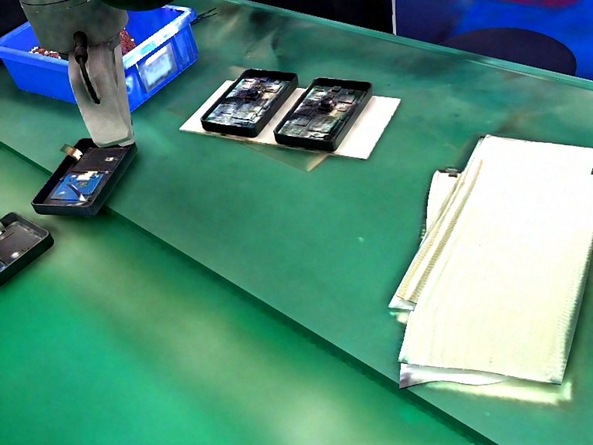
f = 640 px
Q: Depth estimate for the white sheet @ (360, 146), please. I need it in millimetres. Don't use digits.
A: Seven hundred four millimetres.
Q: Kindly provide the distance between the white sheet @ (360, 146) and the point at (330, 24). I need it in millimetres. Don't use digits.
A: Three hundred ten millimetres.
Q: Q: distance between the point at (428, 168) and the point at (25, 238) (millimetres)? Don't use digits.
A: Four hundred thirty-five millimetres.
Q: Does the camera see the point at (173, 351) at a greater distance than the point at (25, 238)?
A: No.
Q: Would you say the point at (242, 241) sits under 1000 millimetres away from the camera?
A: Yes.
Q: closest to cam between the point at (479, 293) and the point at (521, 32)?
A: The point at (479, 293).
